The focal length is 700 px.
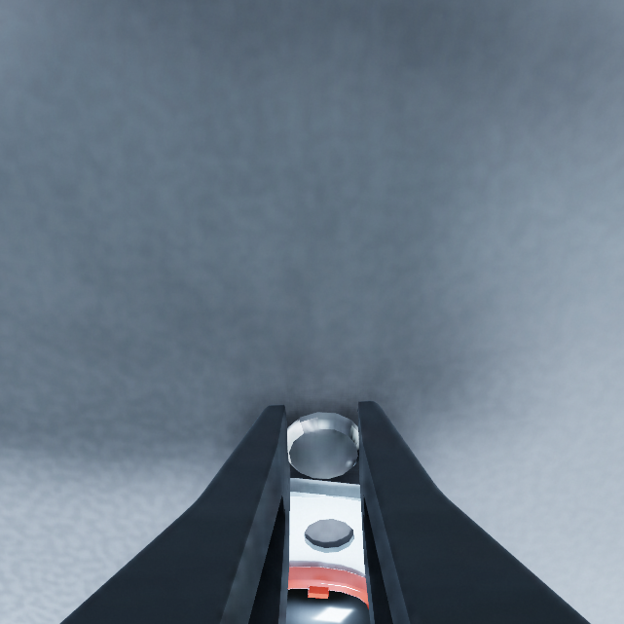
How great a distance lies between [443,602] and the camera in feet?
0.200

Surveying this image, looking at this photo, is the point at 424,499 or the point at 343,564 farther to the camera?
the point at 343,564

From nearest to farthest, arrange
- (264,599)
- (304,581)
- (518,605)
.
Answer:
(518,605) < (264,599) < (304,581)

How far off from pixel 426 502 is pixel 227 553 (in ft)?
0.075

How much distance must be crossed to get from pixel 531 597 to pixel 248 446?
46 millimetres

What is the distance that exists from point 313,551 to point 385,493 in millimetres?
69

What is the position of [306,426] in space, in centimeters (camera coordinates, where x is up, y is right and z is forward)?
(-1.9, -0.1, 11.5)

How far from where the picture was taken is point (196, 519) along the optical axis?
3.06 inches

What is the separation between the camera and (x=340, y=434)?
114 mm

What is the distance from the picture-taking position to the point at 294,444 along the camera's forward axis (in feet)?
0.380

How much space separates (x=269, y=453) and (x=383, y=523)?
0.075 feet

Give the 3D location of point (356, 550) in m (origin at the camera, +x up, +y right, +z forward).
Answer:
(-0.049, 0.009, 0.143)

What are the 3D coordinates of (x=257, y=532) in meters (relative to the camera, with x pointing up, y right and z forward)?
(-0.025, -0.006, 0.080)

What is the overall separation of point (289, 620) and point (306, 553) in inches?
0.58

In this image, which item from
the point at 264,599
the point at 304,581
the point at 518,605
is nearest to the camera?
the point at 518,605

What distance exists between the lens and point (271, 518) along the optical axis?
0.091m

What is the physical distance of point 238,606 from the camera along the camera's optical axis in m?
0.069

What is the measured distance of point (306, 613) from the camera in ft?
0.477

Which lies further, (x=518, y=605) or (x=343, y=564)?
(x=343, y=564)

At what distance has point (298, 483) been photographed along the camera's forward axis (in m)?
0.128

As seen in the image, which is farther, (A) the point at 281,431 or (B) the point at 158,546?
(A) the point at 281,431

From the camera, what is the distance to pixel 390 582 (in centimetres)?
7.2
